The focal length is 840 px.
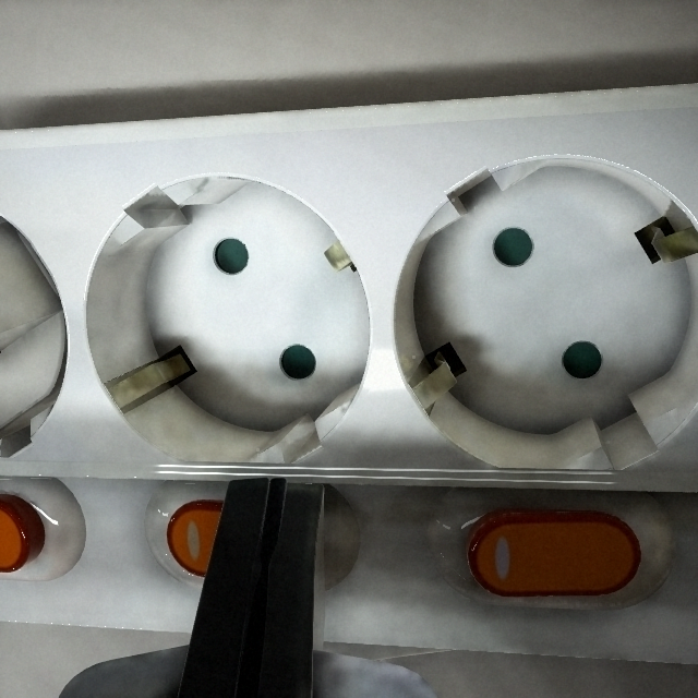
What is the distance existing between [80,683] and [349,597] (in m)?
0.05

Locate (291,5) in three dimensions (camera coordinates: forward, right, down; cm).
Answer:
(14.2, -1.0, -5.8)

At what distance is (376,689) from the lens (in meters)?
0.08

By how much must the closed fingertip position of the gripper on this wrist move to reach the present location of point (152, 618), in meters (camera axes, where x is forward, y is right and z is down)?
(0.020, -0.021, 0.015)

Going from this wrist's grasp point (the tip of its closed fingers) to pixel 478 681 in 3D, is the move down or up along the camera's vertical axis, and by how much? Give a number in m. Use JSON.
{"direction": "down", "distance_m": 0.036}

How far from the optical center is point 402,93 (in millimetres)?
141

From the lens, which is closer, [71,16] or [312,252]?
[312,252]

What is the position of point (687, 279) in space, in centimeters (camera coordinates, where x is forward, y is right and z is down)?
(11.5, 4.6, -0.9)

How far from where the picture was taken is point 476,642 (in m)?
0.12

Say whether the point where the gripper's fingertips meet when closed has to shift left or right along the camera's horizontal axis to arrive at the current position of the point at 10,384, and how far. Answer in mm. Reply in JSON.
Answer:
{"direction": "left", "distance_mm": 40}

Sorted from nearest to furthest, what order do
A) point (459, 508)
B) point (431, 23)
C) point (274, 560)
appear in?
1. point (274, 560)
2. point (459, 508)
3. point (431, 23)

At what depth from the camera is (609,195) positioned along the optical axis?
115 millimetres

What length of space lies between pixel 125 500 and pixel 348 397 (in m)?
0.04

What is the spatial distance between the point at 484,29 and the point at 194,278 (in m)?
0.06

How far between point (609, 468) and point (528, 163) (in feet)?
0.13

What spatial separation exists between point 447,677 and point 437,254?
0.275 feet

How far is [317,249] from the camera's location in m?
0.12

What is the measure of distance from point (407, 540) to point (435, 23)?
0.08 metres

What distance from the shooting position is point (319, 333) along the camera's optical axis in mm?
127

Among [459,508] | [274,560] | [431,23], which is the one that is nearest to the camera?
[274,560]

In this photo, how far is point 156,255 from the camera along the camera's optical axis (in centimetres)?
13.0

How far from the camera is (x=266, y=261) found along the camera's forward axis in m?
0.13

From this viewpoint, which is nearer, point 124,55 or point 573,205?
point 573,205

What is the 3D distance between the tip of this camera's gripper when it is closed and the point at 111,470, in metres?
0.03

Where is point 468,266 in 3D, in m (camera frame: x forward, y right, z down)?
(0.121, 0.017, -0.012)

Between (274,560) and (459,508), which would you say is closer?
(274,560)

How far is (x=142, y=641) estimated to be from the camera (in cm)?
16.9
